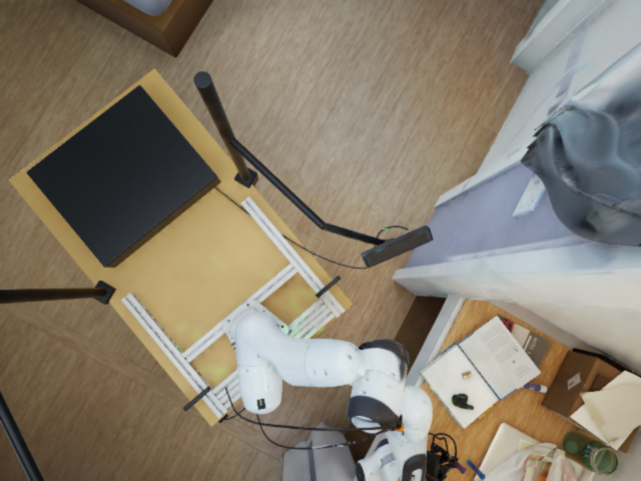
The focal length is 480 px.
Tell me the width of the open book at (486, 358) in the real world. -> ~0.3 metres.
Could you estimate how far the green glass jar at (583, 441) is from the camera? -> ~1.5 metres.
